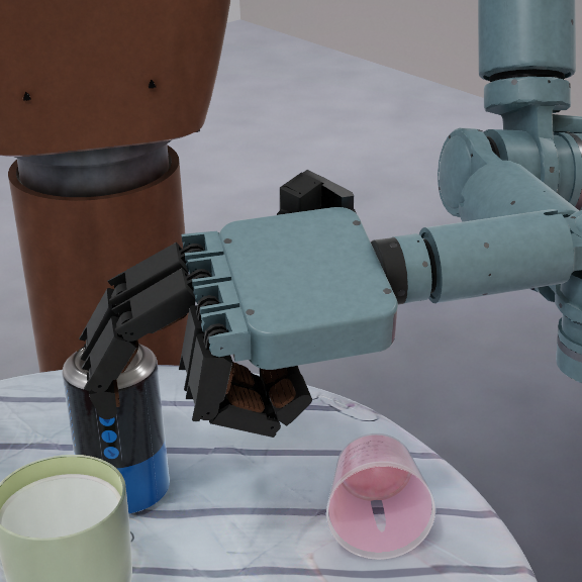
How wide does the hand have to open to take the pink cup at (349, 497)?
Options: 5.3 cm | 7.6 cm | 11.0 cm
Answer:
7.6 cm
need distance the pink cup at (349, 497) to the pale green cup at (32, 557)
Options: 25.6 cm | 12.3 cm
Answer:
25.6 cm
